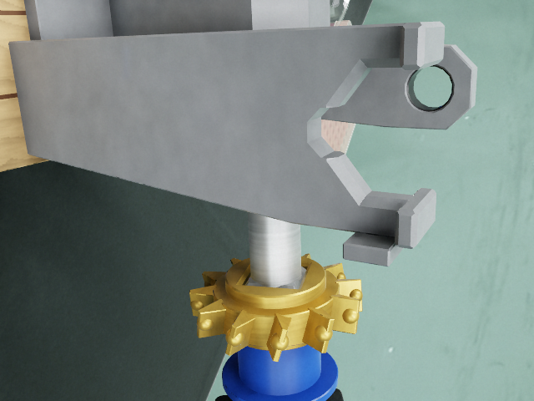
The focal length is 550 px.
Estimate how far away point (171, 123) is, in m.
0.107
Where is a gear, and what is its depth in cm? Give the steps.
Pixel: (219, 304)
Opposite edges: (192, 314), (362, 302)
Size in the image = √((362 − 192)² + (314 − 302)²) = 170 px
Actual size ≈ 4.4 cm
Distance = focal length × actual size / size in the image = 550 × 4.4 / 170 = 14.2 cm
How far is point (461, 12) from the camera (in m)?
1.021
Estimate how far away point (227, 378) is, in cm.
15.7
